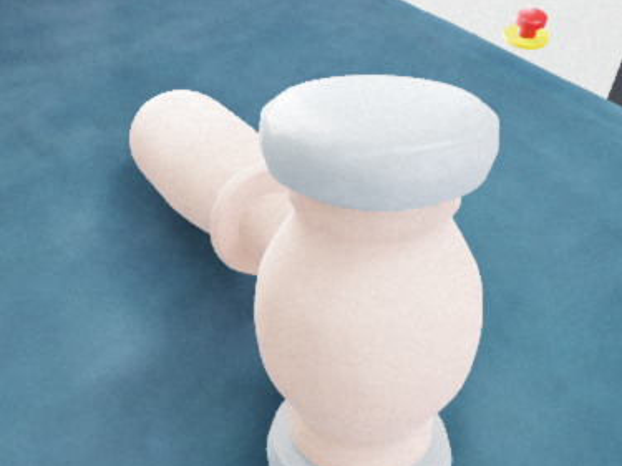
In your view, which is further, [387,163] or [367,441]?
[367,441]

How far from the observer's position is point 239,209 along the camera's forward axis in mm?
133

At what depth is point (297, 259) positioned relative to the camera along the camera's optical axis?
0.318ft

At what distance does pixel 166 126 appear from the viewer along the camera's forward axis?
0.159 meters

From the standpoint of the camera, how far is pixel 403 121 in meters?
0.086

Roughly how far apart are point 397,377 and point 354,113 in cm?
3.6

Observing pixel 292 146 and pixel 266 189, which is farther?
pixel 266 189

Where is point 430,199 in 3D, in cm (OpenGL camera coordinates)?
(1.5, 0.4, -8.5)

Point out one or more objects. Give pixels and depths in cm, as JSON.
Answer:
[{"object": "toy hammer", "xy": [342, 289], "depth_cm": 9.3}]

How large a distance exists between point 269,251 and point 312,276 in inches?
0.50

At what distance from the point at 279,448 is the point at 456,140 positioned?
0.211ft

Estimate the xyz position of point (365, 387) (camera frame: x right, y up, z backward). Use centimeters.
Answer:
(0.8, -2.1, -9.5)

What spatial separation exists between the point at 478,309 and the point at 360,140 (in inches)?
1.37

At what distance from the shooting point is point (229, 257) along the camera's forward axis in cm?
13.6

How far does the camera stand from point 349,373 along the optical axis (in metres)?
0.095

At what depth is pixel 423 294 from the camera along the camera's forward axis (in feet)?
0.306

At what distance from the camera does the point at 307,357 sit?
3.79 inches

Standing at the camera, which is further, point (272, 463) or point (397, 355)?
point (272, 463)
